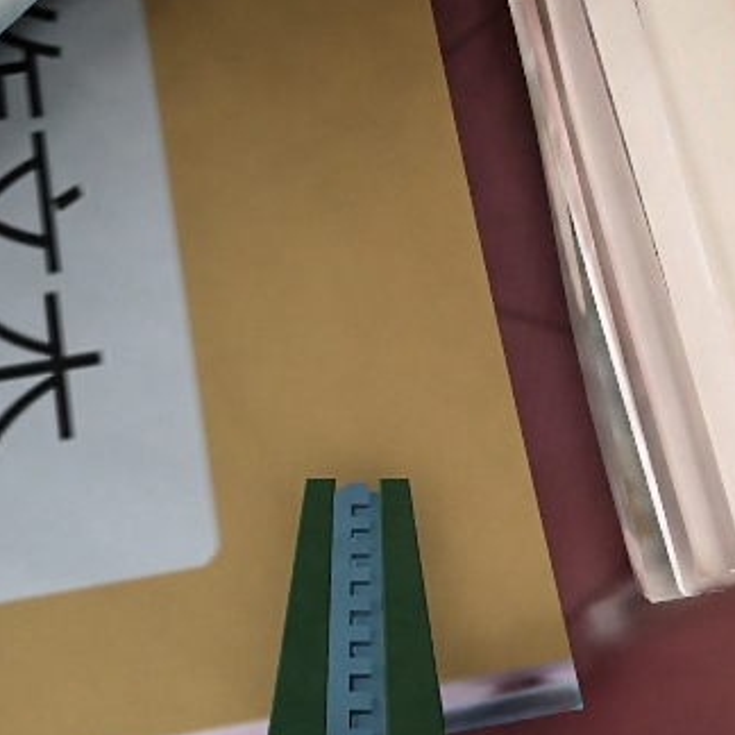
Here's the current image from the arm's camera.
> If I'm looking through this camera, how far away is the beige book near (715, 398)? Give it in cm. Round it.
I'd estimate 12 cm.
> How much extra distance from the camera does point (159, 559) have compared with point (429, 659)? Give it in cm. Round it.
Point (159, 559) sits 5 cm further back.
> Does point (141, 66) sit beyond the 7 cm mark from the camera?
yes
